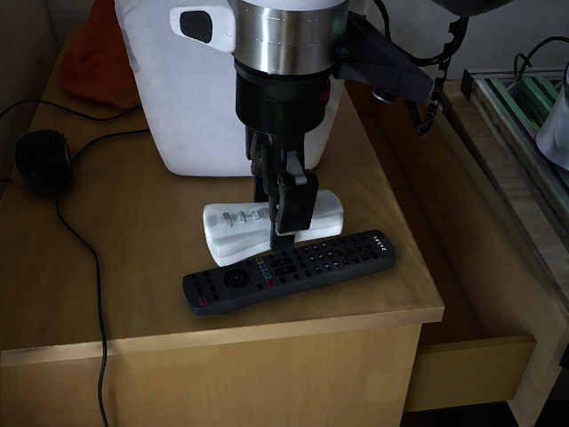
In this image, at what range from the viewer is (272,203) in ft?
1.63

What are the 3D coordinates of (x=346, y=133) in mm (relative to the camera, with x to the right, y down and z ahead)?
(86, -111, 816)

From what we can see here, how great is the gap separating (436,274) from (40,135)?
1.966 ft

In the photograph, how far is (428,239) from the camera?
974 mm

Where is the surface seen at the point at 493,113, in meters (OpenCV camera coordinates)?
(0.311, -0.149, 0.873)

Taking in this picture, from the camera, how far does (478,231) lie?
810 mm

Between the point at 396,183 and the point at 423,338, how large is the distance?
1.196 feet

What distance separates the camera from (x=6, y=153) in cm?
85.6

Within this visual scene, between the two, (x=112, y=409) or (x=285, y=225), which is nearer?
(x=285, y=225)

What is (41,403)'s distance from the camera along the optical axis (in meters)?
0.58

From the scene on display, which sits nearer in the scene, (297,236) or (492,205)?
(297,236)

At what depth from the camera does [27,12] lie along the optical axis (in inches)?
40.59

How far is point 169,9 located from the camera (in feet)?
1.86

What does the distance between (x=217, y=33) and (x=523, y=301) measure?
0.49 metres

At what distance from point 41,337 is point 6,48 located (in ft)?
1.82

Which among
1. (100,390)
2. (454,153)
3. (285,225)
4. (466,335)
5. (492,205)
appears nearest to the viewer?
(285,225)

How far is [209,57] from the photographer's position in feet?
1.97
